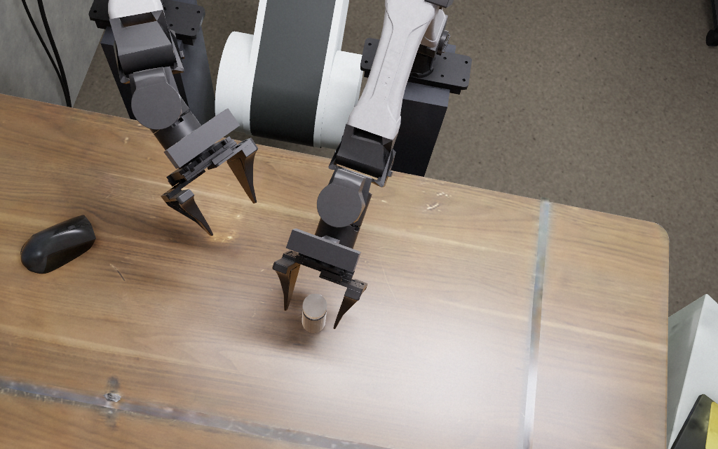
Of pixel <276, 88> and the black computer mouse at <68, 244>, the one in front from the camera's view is the black computer mouse at <68, 244>.
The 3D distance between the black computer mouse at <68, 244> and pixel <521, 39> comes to 182 cm.
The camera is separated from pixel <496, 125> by 235 cm.
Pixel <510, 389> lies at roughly 112 cm from the camera.
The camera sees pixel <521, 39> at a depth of 249 cm.
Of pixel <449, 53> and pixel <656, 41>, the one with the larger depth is pixel <656, 41>.
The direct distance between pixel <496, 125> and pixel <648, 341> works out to 128 cm.
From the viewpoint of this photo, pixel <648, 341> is 117 cm away.
